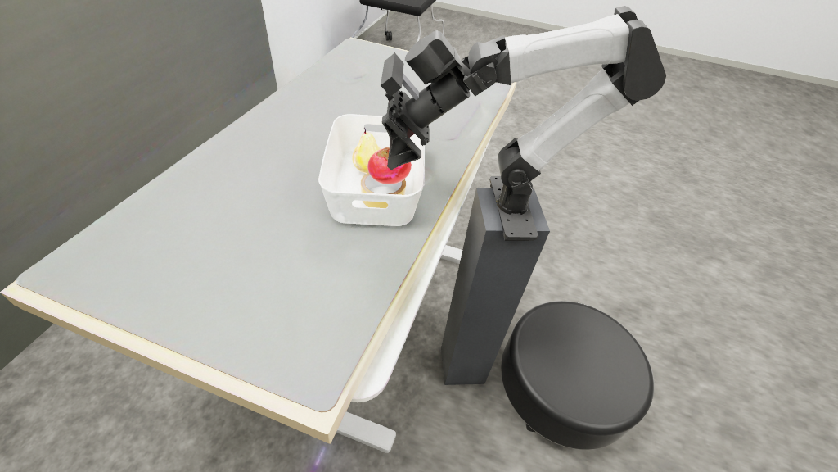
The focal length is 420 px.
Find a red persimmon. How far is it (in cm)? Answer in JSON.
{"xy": [393, 177], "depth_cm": 84.0}
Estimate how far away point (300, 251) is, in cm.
81.1
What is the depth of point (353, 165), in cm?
97.0
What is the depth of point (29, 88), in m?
1.219
